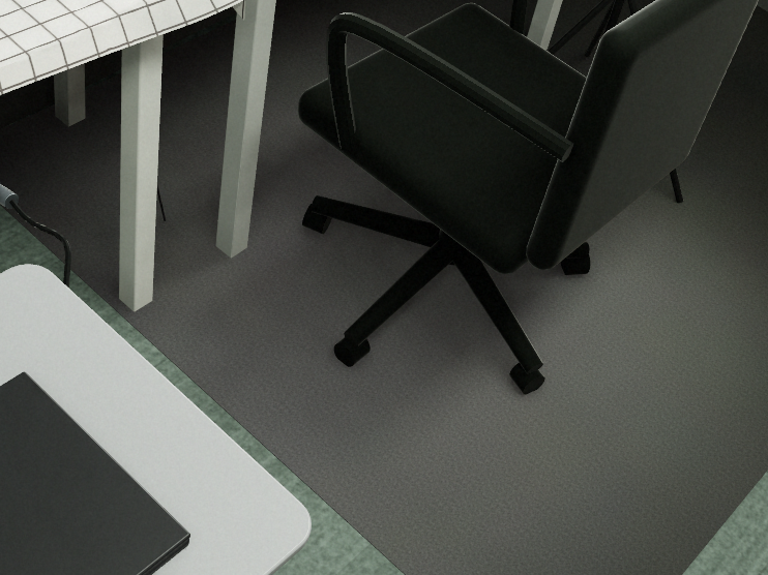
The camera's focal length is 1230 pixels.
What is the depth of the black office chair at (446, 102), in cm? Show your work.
Actual size ≈ 56.7 cm
Endpoints: (326, 48), (644, 192)
Size in pixels = √((644 − 326)² + (192 − 48)²) = 349 px
Depth = focal length × actual size / size in pixels = 1230 × 56.7 / 349 = 199.8 cm
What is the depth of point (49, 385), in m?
1.145
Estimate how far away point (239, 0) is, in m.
1.754
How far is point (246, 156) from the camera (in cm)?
219.9
